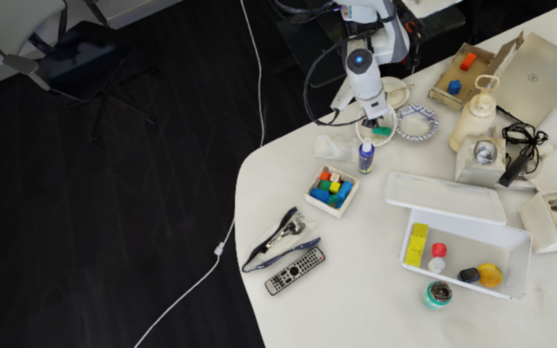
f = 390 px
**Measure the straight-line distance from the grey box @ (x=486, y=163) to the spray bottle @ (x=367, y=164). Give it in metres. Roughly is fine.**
0.3 m

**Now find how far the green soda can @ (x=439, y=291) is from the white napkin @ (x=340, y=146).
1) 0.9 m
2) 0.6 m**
2

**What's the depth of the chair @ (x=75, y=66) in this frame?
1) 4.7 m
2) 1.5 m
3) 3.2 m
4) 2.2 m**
4

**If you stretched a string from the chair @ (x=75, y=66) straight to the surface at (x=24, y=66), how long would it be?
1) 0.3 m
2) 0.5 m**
1

